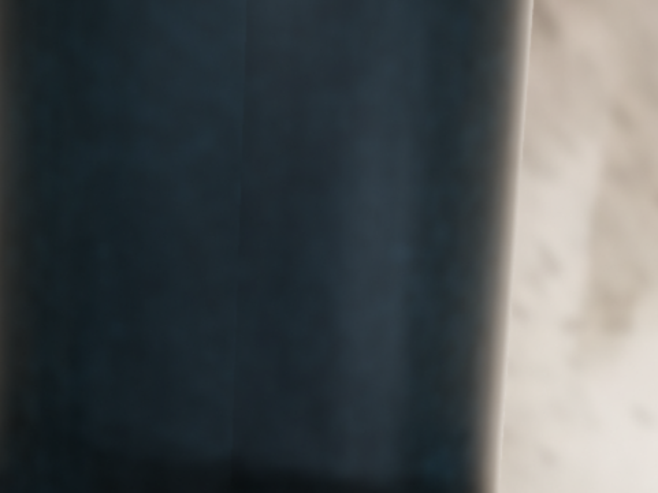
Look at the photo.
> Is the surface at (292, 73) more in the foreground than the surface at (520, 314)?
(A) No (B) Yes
(B) Yes
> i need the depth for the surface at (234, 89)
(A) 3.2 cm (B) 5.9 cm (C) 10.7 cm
(C) 10.7 cm
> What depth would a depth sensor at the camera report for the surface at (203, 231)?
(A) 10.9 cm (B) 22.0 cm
(A) 10.9 cm
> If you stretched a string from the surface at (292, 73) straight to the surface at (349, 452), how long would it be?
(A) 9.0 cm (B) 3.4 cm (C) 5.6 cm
(B) 3.4 cm
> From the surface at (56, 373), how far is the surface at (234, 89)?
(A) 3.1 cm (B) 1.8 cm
(A) 3.1 cm
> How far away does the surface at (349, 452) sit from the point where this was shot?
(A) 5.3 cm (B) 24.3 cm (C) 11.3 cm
(C) 11.3 cm
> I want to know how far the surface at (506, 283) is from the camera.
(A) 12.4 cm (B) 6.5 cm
(A) 12.4 cm
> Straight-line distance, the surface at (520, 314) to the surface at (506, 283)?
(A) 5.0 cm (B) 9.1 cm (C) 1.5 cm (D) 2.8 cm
(A) 5.0 cm
